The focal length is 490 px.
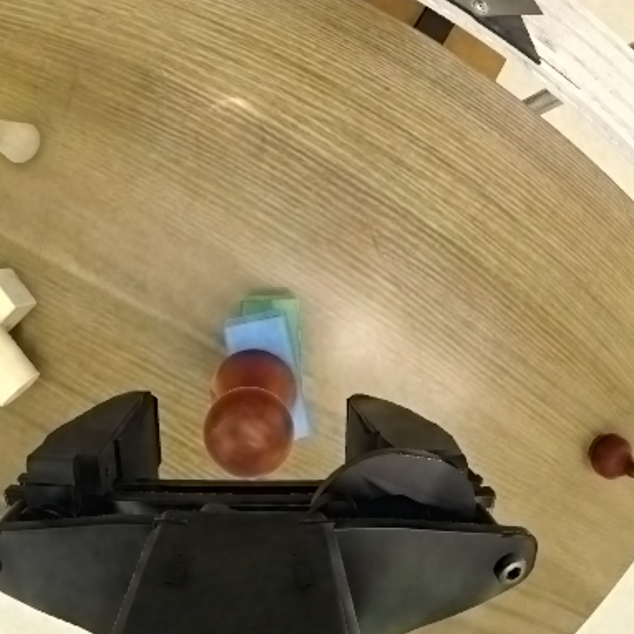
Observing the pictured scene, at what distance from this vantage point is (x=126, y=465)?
95mm

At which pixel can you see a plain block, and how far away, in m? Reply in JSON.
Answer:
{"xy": [12, 297], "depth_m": 0.236}

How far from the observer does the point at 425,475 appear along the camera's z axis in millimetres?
79

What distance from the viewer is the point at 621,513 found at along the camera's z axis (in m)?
0.33

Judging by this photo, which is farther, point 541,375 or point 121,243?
point 541,375

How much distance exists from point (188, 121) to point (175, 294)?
100mm

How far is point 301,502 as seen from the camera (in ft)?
0.28

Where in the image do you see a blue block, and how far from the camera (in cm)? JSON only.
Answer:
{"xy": [254, 331], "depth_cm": 22.0}

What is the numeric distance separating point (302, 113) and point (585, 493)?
325 mm

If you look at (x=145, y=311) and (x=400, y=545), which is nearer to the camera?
(x=400, y=545)

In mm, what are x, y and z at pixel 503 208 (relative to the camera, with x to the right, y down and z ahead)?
(115, -68, 287)

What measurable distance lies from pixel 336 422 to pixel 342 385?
2.3 cm

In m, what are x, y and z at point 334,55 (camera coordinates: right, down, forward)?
(0.014, -0.155, 0.266)

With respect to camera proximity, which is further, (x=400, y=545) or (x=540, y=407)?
(x=540, y=407)

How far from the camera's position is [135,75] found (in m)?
0.26

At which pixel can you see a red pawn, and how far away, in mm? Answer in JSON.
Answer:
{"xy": [256, 384], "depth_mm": 192}

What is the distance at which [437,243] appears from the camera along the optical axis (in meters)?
0.28

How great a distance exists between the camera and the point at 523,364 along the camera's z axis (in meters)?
0.30

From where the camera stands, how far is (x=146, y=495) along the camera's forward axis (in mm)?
85

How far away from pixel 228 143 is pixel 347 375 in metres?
0.15
